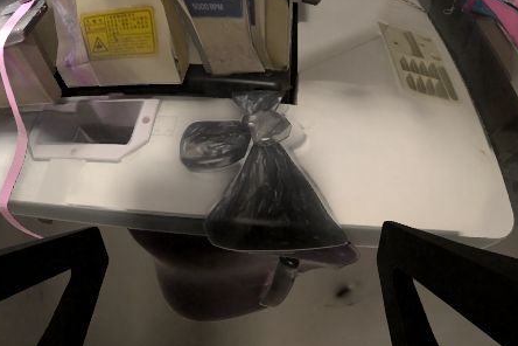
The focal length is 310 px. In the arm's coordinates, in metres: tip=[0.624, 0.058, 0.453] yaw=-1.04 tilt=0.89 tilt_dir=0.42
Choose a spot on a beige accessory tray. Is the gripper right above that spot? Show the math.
Beige accessory tray: pixel (410, 67)
Where the gripper would land: (239, 314)
Offset right in the picture ≈ 0.195 m
Offset up in the picture ≈ 0.271 m
Picture right, in the arm's axes = (cos(yaw), sin(yaw)) = (cos(-1.04), sin(-1.04)) = (0.506, -0.862)
Picture up, in the arm's axes = (-sin(yaw), cos(yaw)) = (0.862, 0.506)
Move = offset right × picture right + offset up × picture up = 0.195 × (0.506, -0.862) + 0.271 × (0.862, 0.506) = (0.332, -0.031) m
New position = tip + move = (0.624, 0.058) + (0.332, -0.031) = (0.956, 0.027) m
Distance to move = √(0.332² + (-0.031)²) = 0.333 m
Lined up (within 0.02 m)? 0.333 ≥ 0.02, so no
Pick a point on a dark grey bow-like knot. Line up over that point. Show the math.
Dark grey bow-like knot: pixel (258, 219)
Where the gripper would land: (239, 314)
Offset right in the picture ≈ 0.014 m
Offset up in the picture ≈ 0.053 m
Picture right, in the arm's axes = (cos(yaw), sin(yaw)) = (cos(-1.04), sin(-1.04)) = (0.506, -0.862)
Picture up, in the arm's axes = (-sin(yaw), cos(yaw)) = (0.862, 0.506)
Move = offset right × picture right + offset up × picture up = 0.014 × (0.506, -0.862) + 0.053 × (0.862, 0.506) = (0.053, 0.015) m
New position = tip + move = (0.624, 0.058) + (0.053, 0.015) = (0.677, 0.073) m
Distance to move = √(0.053² + 0.015²) = 0.055 m
Lined up to begin with (within 0.02 m)? 0.055 ≥ 0.02, so no
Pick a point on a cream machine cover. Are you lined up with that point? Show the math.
Cream machine cover: pixel (103, 27)
Where the gripper would land: (239, 314)
Offset right in the picture ≈ -0.123 m
Offset up in the picture ≈ 0.180 m
Picture right, in the arm's axes = (cos(yaw), sin(yaw)) = (cos(-1.04), sin(-1.04)) = (0.506, -0.862)
Picture up, in the arm's axes = (-sin(yaw), cos(yaw)) = (0.862, 0.506)
Move = offset right × picture right + offset up × picture up = -0.123 × (0.506, -0.862) + 0.180 × (0.862, 0.506) = (0.093, 0.197) m
New position = tip + move = (0.624, 0.058) + (0.093, 0.197) = (0.717, 0.255) m
Distance to move = √(0.093² + 0.197²) = 0.218 m
Lined up (within 0.02 m)? 0.218 ≥ 0.02, so no
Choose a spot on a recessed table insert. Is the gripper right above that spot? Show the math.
Recessed table insert: pixel (102, 130)
Where the gripper would land: (239, 314)
Offset right in the picture ≈ -0.154 m
Offset up in the picture ≈ 0.156 m
Picture right, in the arm's axes = (cos(yaw), sin(yaw)) = (cos(-1.04), sin(-1.04)) = (0.506, -0.862)
Picture up, in the arm's axes = (-sin(yaw), cos(yaw)) = (0.862, 0.506)
Move = offset right × picture right + offset up × picture up = -0.154 × (0.506, -0.862) + 0.156 × (0.862, 0.506) = (0.057, 0.212) m
New position = tip + move = (0.624, 0.058) + (0.057, 0.212) = (0.681, 0.270) m
Distance to move = √(0.057² + 0.212²) = 0.220 m
Lined up (within 0.02 m)? 0.220 ≥ 0.02, so no
